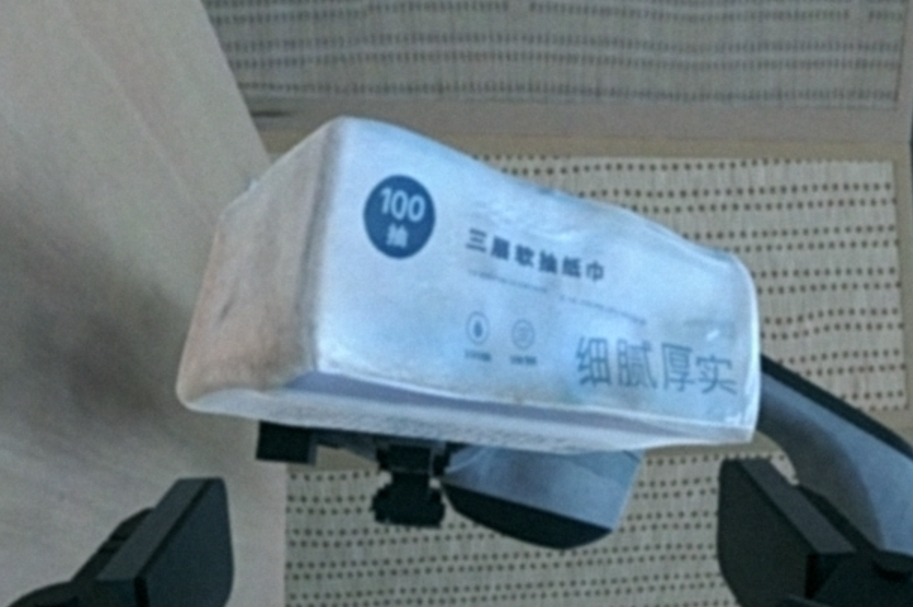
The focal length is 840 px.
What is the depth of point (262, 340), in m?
0.19
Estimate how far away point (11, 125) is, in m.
0.38
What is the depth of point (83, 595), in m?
0.10
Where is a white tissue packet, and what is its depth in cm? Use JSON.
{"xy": [458, 346], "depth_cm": 20.0}
